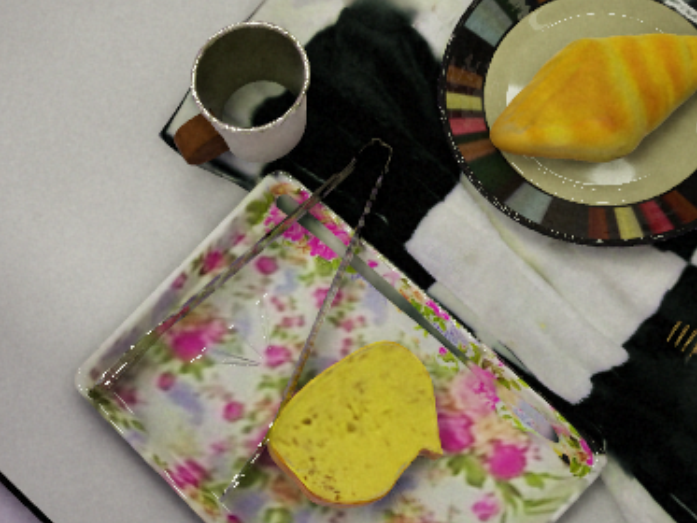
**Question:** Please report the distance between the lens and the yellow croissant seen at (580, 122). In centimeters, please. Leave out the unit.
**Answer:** 63.6

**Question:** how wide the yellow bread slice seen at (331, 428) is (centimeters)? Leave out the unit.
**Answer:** 11.4

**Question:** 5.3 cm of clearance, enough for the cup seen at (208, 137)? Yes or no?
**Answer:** No.

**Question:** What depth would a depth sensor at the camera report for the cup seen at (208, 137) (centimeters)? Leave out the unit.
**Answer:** 67.1

